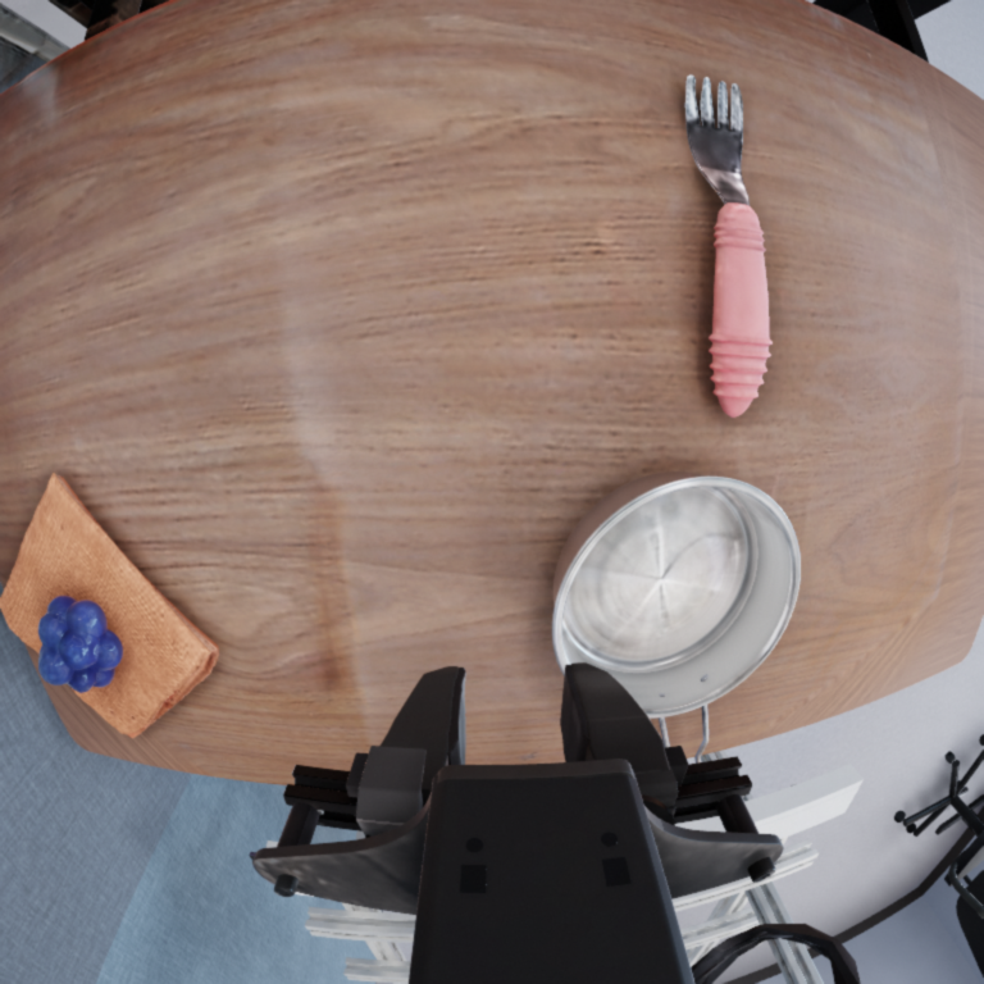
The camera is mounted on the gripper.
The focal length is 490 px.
(1) can u tell if the point at (297, 169) is left or right of gripper
Solution: left
(2) On which side, left or right, of the fingers is the folded cloth seen at (160, 631)?
Solution: left
(3) Left of the end effector or right of it, where's the silver metal pan seen at (698, 568)?
Solution: right
(4) The silver metal pan seen at (698, 568): still ahead of the fingertips after they advance 2.8 cm in the direction they face? Answer yes or no.
Solution: yes
(5) tool tip to the fork seen at (732, 369), distance please
Solution: 12.7 cm
(6) Compute the distance between the fingertips and the blue grapes seen at (81, 645).
Solution: 18.2 cm
(7) In the wrist view, how should the gripper be shifted to sit in line with the point at (23, 297)?
Solution: 21.4 cm to the left, 13.6 cm up
